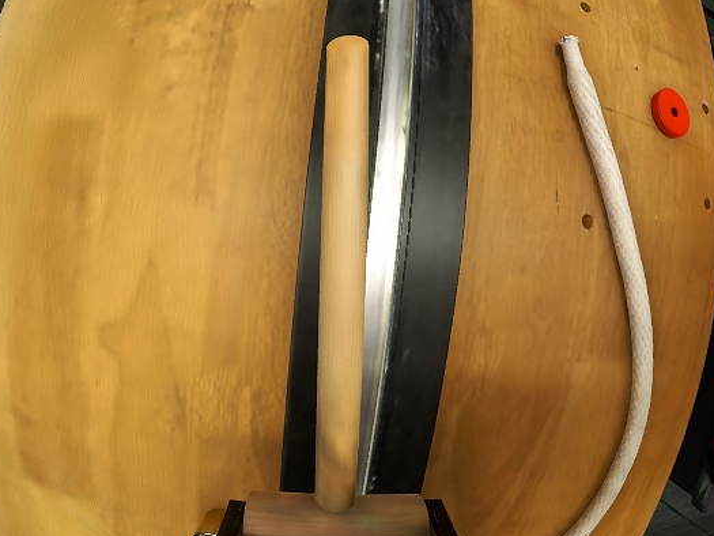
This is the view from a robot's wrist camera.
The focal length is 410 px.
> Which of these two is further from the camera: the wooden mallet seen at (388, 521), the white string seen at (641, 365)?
the white string
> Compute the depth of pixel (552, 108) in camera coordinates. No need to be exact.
approximately 23cm
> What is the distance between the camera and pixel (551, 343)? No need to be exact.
approximately 23cm
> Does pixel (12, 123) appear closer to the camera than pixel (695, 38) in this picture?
yes
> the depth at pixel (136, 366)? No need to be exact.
approximately 22cm
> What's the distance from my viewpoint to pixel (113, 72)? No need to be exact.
approximately 21cm
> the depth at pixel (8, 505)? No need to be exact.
approximately 21cm
